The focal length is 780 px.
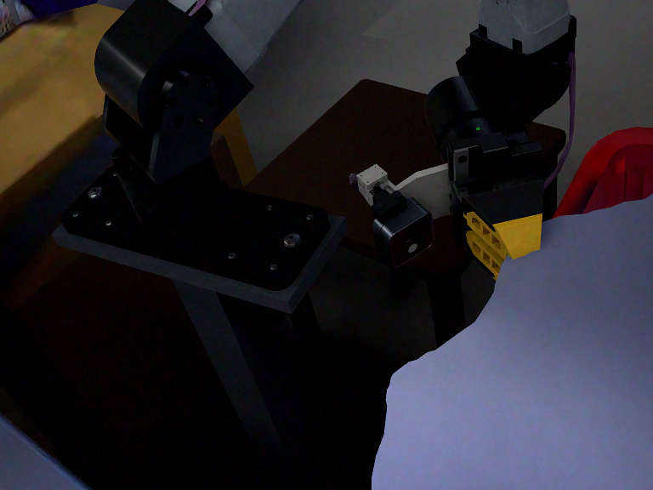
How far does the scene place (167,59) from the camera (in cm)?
44.6

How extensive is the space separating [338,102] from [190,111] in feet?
2.384

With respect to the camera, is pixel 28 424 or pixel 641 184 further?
pixel 28 424

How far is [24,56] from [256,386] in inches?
35.45

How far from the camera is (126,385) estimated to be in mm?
1234

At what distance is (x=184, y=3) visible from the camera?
18.31 inches

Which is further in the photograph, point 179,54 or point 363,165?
point 363,165

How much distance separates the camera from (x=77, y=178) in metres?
1.114

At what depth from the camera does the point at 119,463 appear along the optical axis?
1.175m

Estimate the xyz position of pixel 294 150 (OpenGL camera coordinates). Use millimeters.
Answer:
(-45, 133, -1105)

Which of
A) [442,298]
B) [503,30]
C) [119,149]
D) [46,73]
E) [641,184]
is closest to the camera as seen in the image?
[119,149]

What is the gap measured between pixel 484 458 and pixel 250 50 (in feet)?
0.922

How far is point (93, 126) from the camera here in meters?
1.107

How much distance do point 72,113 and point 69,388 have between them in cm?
40.0

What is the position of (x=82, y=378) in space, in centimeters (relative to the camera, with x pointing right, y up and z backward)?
(-36.1, -19.7, -115.8)

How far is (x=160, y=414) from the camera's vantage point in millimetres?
1319

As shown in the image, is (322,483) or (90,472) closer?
(322,483)

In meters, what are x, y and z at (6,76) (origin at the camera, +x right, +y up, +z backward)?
(-0.516, 0.271, -1.261)

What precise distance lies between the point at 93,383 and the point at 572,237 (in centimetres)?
84.5

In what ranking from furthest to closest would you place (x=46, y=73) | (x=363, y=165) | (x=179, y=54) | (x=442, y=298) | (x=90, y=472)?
(x=46, y=73)
(x=90, y=472)
(x=363, y=165)
(x=442, y=298)
(x=179, y=54)

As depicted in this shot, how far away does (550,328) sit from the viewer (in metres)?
0.506

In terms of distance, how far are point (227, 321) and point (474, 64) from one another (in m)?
0.311

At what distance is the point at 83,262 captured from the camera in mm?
1092
